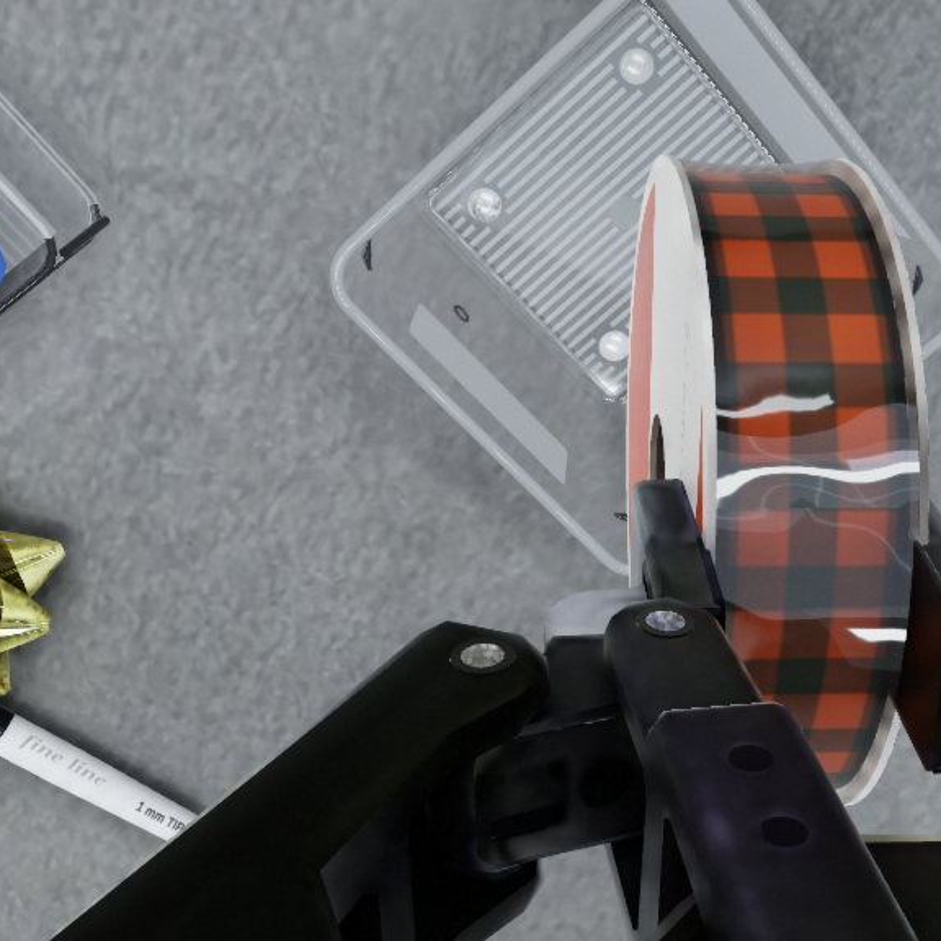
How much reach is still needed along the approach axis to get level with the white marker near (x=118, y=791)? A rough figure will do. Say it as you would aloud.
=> seven inches
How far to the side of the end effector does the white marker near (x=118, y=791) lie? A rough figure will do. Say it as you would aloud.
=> left six inches
